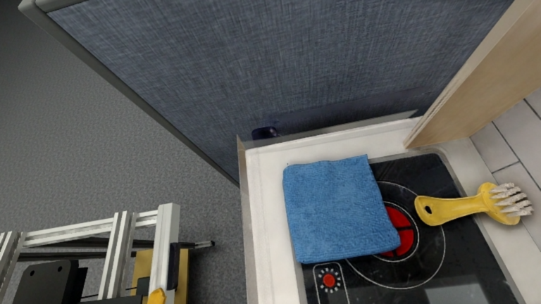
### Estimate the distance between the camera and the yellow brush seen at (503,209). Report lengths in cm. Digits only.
20.3

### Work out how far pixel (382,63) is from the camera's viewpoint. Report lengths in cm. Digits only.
29.5

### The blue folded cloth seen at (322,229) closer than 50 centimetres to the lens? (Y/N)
Y

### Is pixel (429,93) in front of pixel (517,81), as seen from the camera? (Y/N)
N

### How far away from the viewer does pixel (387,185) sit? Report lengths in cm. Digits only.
24.4

